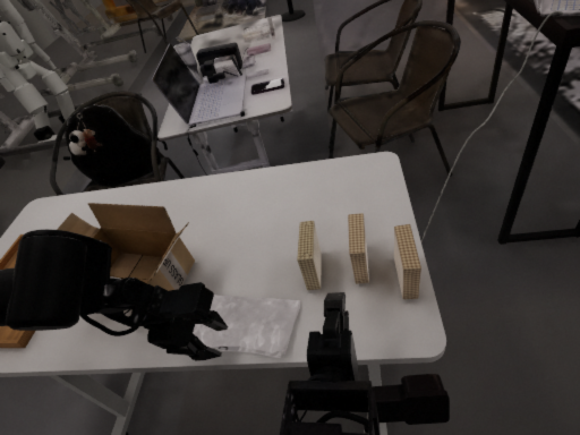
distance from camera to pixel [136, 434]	1.40 metres
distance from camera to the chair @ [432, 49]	1.72 metres
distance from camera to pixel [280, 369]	1.46 metres
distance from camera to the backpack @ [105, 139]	1.70 metres
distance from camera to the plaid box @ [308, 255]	0.69 metres
